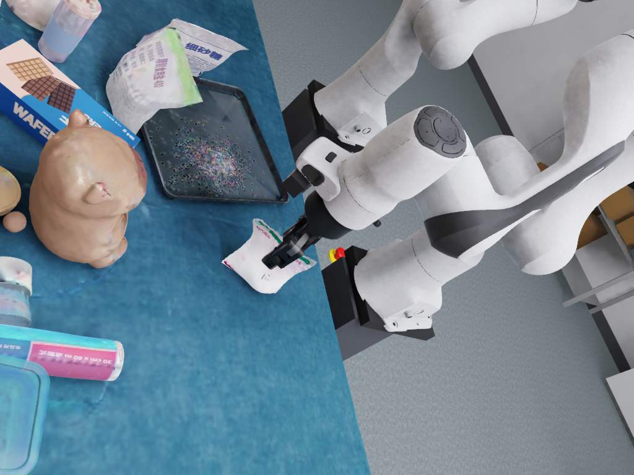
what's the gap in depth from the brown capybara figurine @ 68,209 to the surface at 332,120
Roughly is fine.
Approx. 72 cm.
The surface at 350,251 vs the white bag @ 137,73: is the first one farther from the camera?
Yes.
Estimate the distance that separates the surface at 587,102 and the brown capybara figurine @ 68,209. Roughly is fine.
Approx. 61 cm.
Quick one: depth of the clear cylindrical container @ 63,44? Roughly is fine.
Approx. 87 cm.
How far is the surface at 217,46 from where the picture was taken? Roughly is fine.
Approx. 101 cm.
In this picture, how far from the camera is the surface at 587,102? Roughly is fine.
Approx. 67 cm.
